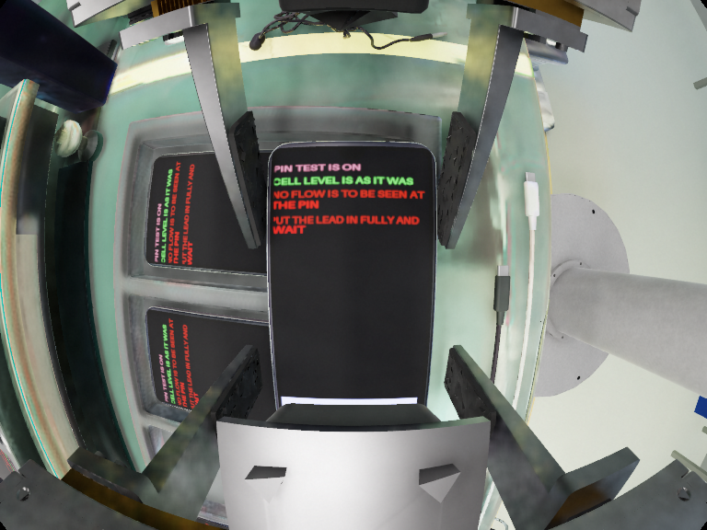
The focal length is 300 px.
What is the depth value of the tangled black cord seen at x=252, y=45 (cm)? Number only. 16
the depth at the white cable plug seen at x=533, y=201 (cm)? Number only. 17
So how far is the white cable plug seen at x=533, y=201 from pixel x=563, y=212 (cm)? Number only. 56
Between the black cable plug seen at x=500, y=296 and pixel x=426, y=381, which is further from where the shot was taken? black cable plug seen at x=500, y=296
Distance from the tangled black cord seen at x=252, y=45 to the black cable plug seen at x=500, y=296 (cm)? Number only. 23
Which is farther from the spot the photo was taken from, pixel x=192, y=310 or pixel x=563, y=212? pixel x=563, y=212
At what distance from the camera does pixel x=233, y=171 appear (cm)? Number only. 9
